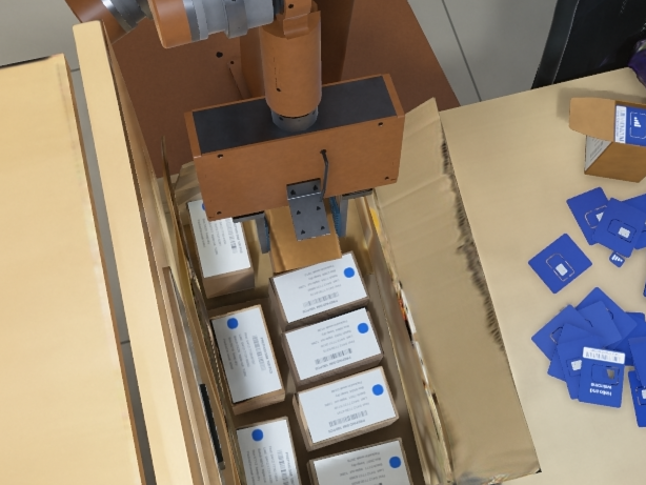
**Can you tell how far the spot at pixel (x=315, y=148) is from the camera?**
approx. 636 millimeters

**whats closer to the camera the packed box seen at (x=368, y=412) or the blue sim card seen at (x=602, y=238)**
the packed box

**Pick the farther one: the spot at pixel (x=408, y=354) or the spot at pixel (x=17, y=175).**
the spot at pixel (x=408, y=354)

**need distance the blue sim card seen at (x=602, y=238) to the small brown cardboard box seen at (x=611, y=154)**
approx. 91 millimeters

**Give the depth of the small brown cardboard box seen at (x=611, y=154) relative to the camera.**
approx. 870 millimeters

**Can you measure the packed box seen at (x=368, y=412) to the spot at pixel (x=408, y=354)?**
approx. 65 millimeters

